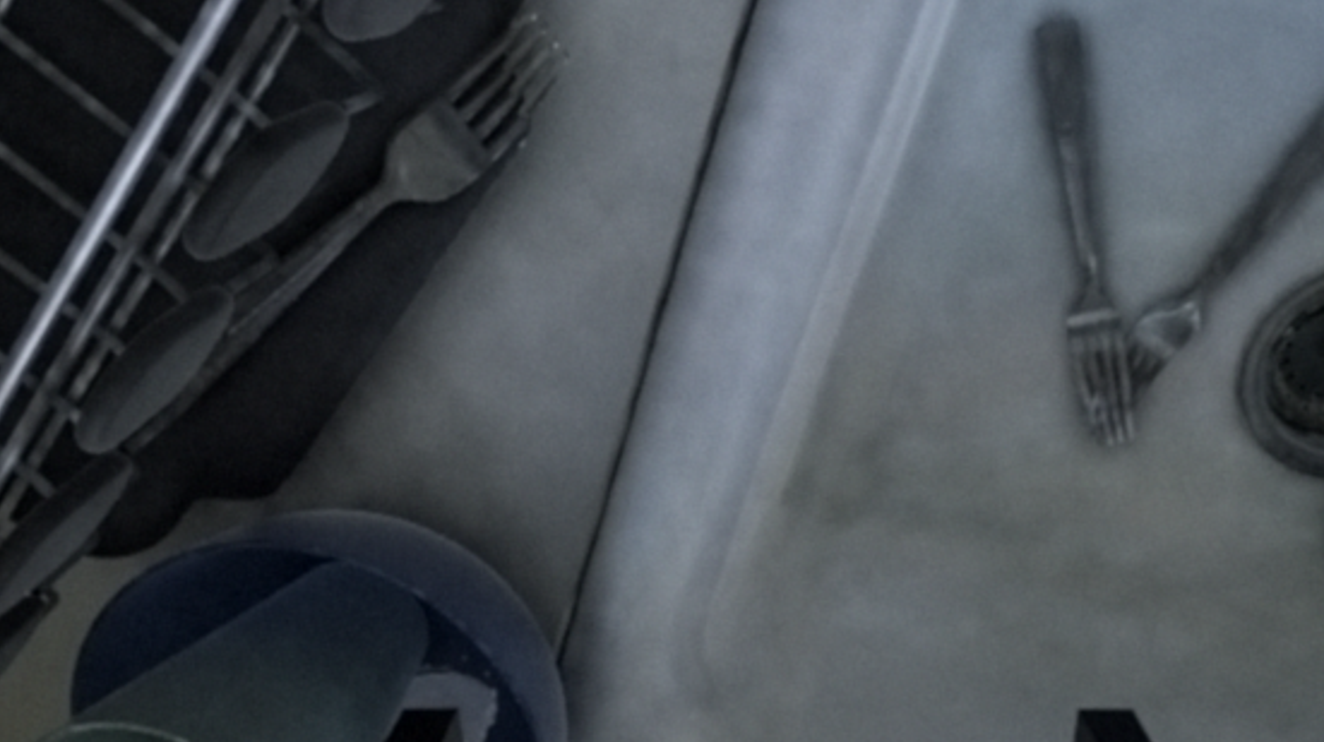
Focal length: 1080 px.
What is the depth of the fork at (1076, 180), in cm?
51.2
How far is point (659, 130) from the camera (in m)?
0.348
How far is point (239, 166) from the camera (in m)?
0.226
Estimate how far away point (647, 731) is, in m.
0.403
